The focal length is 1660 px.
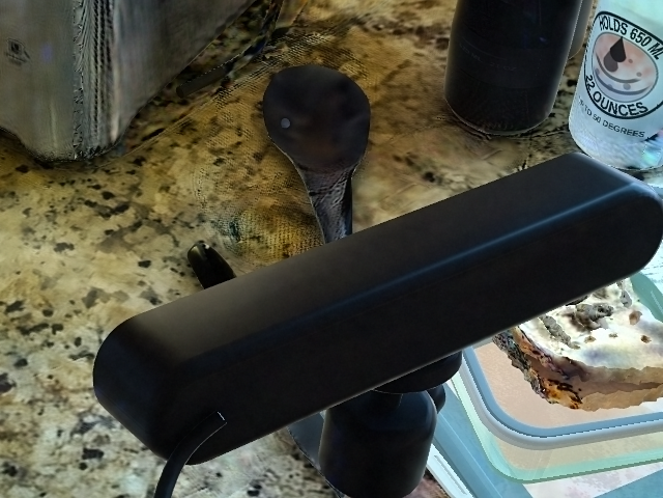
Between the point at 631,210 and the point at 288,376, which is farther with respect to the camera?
the point at 631,210

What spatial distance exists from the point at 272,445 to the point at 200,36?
296 mm

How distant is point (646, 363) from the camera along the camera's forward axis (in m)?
0.844

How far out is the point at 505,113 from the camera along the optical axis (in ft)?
3.306

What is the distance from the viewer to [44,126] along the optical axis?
0.941 m

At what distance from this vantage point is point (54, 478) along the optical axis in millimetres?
806

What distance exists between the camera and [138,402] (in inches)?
15.89

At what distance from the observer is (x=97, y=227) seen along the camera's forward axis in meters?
0.935

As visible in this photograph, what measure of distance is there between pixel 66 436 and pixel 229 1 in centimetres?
33.0

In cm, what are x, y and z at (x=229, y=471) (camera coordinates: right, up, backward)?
(-5.0, -10.9, -82.0)

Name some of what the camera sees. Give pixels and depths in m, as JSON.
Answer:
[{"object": "black serving spoon", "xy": [313, 132], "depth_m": 1.009}, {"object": "glass food container", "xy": [620, 438], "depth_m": 0.770}]

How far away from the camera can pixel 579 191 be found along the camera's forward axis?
473 mm

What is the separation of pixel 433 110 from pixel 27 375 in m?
0.326

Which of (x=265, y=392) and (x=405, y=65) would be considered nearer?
(x=265, y=392)

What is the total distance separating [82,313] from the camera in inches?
34.89

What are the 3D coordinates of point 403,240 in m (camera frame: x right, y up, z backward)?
(0.020, 0.002, -0.451)

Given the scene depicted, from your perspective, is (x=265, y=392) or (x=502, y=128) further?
(x=502, y=128)

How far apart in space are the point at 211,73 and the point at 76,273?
186 mm
